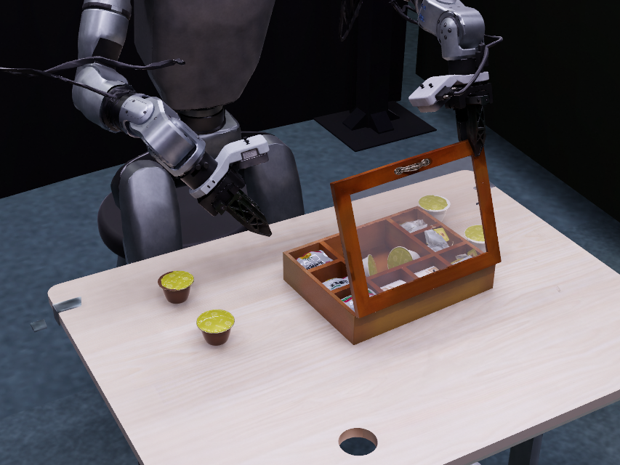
Q1. Kindly provide the distance between the brown wooden compartment box at 433,209 and pixel 613,431. A rough figure will do. Don't use digits.
A1. Ninety-eight centimetres.

Q2. Depth estimate for the green topped capsule at 219,331, please. A rough figure will do. Don't use digits.
A2. One hundred thirty-eight centimetres.

Q3. Of pixel 484,392 and pixel 613,431, which sits deeper in the scene?
A3. Pixel 613,431.

Q4. Please tell me whether the brown wooden compartment box at 433,209 or pixel 101,175 is farther from the camera.
A4. Pixel 101,175.

